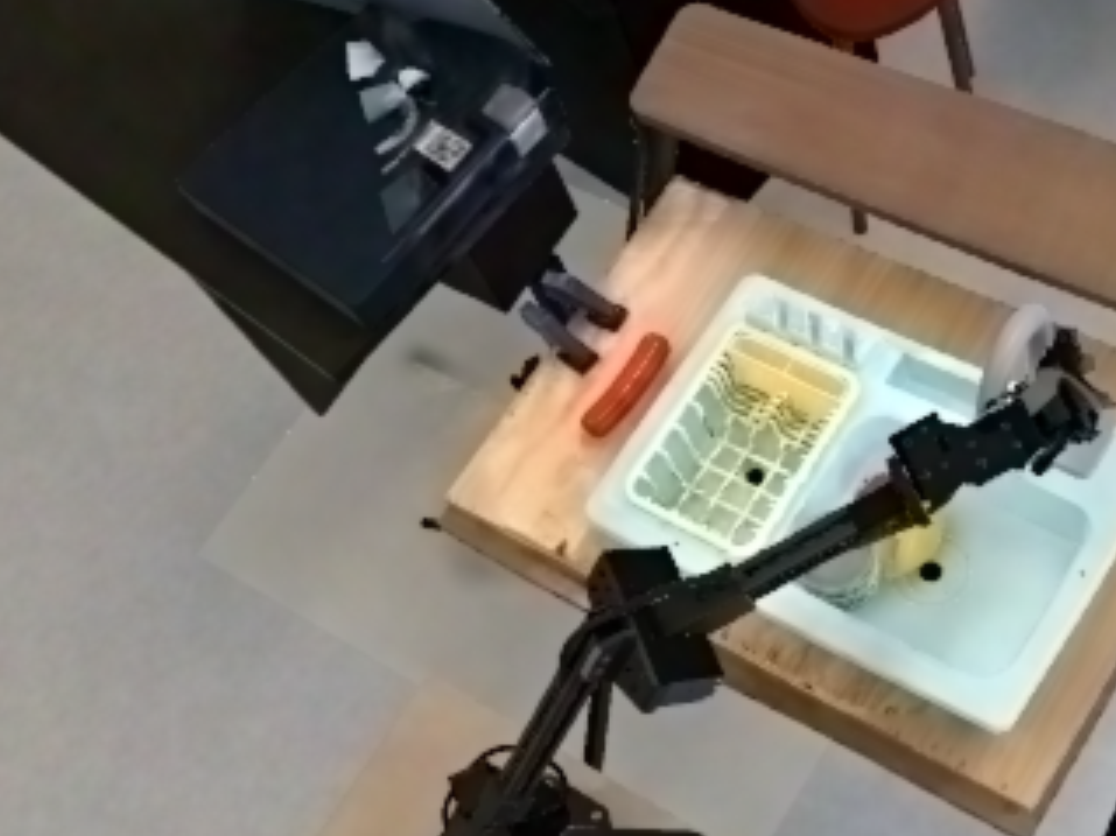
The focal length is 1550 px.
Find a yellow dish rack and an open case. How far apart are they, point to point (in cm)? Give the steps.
Yellow dish rack: at (820, 386), depth ≈ 126.8 cm
Open case: at (421, 85), depth ≈ 160.9 cm
Difference in the image plane ≈ 54.6 cm
Depth difference = 160.9 - 126.8 = 34.1 cm
Total distance = √(difference in the image plane² + depth difference²) = √(54.6² + 34.1²) = 64.4 cm
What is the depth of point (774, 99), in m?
1.355
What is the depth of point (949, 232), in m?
1.270
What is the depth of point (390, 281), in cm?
155.8
